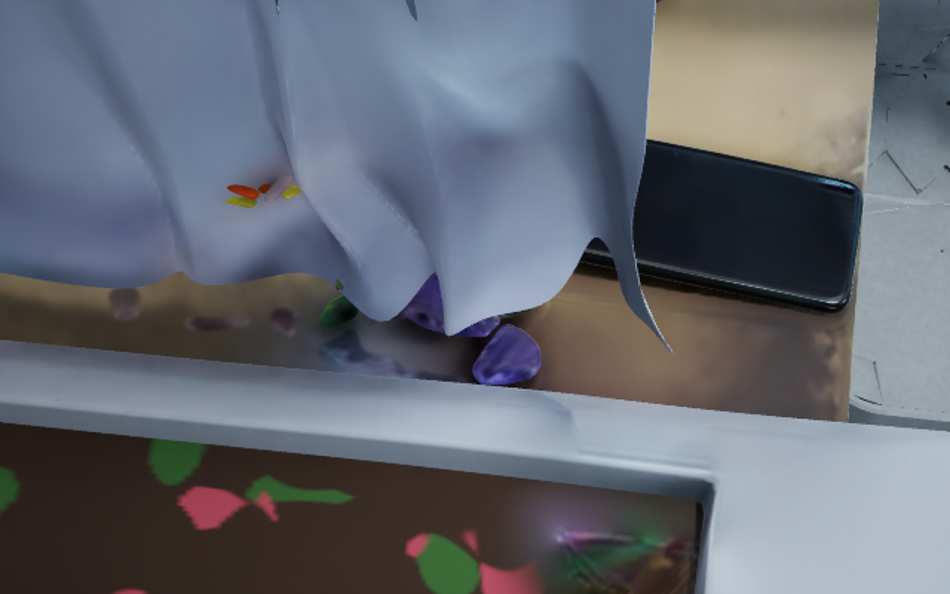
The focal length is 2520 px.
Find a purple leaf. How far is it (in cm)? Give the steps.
Location: (520, 360)
Endpoints: (488, 343), (525, 380)
Size in pixels = sqrt((525 - 488)**2 + (380 - 343)**2) = 52 px
Physical size ~ 2.8 cm
Distance = focal length * physical size / size in pixels = 2520 * 2.8 / 52 = 135.7 cm
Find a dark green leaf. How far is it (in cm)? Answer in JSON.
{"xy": [343, 308], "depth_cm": 131.7}
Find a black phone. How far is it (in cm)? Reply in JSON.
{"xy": [739, 238], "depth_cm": 133.2}
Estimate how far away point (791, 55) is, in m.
1.405
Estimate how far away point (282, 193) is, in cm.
126.9
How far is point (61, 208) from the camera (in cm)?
126.7
